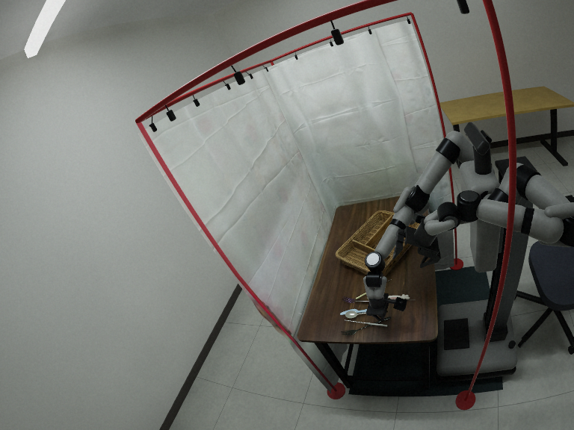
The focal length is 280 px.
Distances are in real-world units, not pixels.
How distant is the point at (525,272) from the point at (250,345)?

Roughly 2.24 m in a straight line.

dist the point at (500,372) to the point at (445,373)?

Somewhere around 0.34 m.

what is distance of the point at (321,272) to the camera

I'd estimate 1.42 m.

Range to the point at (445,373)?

I'd say 1.15 m.

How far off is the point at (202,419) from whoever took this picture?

Looks like 1.62 m.

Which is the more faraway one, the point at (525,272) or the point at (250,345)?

The point at (250,345) is further away.

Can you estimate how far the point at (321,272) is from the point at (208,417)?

I get 1.44 m.

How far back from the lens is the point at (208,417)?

1.62 m from the camera.

